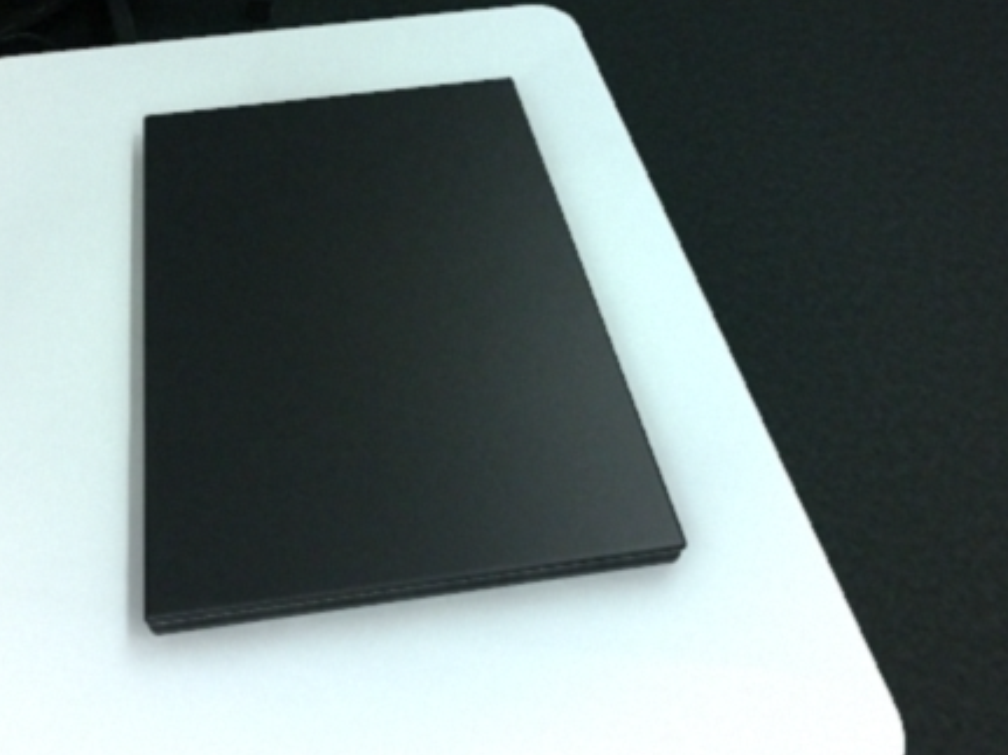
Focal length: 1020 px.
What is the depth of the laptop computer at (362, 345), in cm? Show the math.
Actual size ≈ 22.9 cm
Edge pixels: (142, 377), (600, 312)
Size in pixels = √((600 - 142)² + (377 - 312)²) = 463 px
Distance = focal length · actual size / size in pixels = 1020 · 22.9 / 463 = 50.4 cm
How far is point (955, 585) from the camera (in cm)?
127.2
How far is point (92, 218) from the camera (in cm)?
58.7
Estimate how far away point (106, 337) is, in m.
0.531
